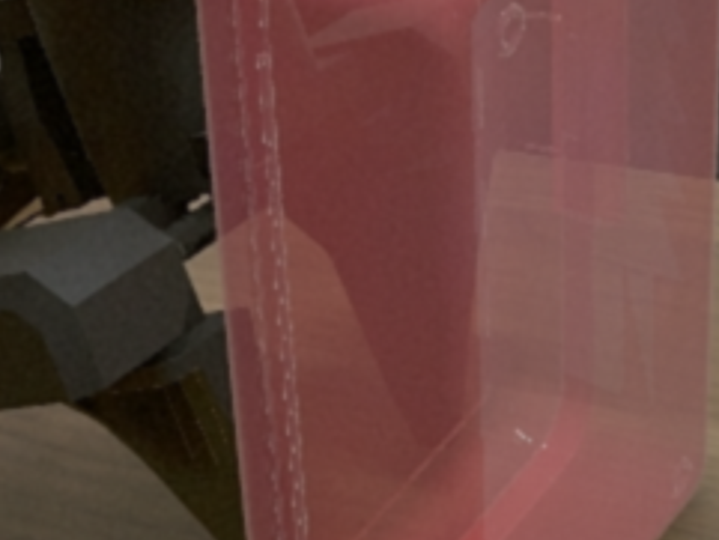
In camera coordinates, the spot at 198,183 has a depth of 61.9 cm.
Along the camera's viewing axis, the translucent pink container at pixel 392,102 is 50.1 cm out.
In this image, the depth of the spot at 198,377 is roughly 59.6 cm.
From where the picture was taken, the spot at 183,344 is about 59.3 cm away.
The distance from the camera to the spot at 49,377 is 56.8 cm.
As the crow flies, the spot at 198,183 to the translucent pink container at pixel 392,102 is 12.6 cm.
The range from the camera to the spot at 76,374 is 56.7 cm.
